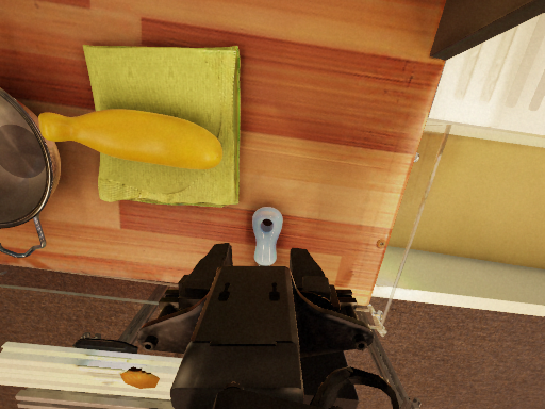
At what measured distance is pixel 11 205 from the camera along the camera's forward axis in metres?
0.173

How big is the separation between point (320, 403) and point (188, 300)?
0.220 ft

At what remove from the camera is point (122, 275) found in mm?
205

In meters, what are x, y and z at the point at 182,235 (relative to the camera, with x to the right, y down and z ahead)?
(-0.073, 0.026, 0.194)

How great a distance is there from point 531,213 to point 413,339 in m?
0.815

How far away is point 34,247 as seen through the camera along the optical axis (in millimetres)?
164

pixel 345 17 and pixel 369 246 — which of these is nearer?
pixel 345 17

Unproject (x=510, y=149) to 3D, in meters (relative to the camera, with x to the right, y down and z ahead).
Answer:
(0.269, -0.062, 0.268)

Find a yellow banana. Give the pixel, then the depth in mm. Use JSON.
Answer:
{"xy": [207, 152], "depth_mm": 131}

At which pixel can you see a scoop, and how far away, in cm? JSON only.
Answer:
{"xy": [267, 236], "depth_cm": 17.2}

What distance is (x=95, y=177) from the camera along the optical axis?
0.587 ft

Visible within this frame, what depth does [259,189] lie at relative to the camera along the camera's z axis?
0.182 metres

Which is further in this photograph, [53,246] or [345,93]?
[53,246]

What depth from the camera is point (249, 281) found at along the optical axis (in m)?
0.081

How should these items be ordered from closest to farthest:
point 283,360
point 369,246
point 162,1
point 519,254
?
point 283,360 → point 162,1 → point 369,246 → point 519,254

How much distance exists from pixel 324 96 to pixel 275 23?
54mm

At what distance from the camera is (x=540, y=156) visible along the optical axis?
268 mm

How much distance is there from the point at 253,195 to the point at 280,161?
0.033 meters

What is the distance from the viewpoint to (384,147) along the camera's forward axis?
0.172m
